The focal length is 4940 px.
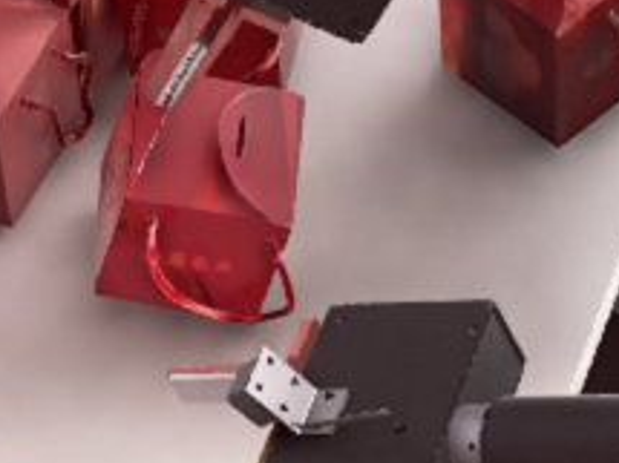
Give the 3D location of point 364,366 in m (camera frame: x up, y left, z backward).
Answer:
(-0.063, -0.025, -2.293)

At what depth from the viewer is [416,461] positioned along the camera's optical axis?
223.5 centimetres

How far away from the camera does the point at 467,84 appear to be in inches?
107.13

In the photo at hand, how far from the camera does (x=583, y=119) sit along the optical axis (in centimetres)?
269.0

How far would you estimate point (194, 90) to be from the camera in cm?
258.8

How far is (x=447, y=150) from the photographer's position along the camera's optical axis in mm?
2690

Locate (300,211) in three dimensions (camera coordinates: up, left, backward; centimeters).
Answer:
(1.1, 0.5, -266.6)

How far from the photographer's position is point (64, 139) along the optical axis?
267.9 cm

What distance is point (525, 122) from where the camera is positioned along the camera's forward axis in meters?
2.699

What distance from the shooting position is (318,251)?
2.648 meters

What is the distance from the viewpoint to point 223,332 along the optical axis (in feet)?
8.576
